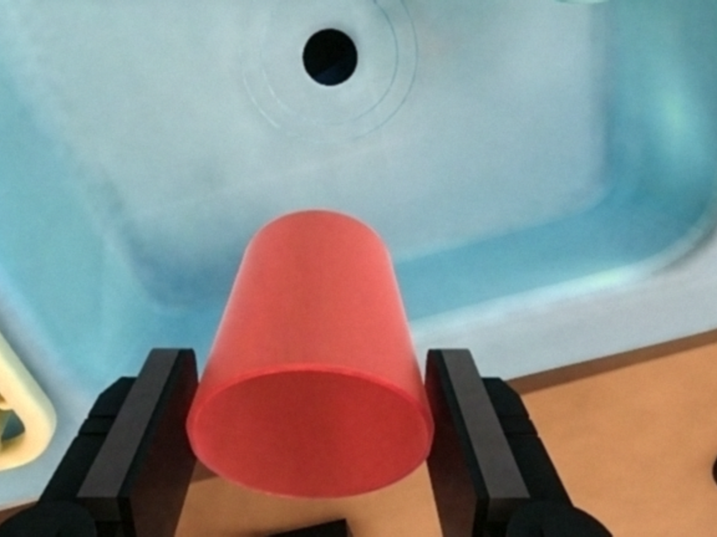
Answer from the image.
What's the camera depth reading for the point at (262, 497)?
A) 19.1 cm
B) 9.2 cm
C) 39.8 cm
C
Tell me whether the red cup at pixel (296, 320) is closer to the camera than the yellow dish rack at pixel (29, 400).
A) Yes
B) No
A
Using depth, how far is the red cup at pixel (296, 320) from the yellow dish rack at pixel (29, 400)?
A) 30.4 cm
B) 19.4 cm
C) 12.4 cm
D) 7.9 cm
C
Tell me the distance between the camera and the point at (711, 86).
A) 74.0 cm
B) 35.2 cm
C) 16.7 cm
C
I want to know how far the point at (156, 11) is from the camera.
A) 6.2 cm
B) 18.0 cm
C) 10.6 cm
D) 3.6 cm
B
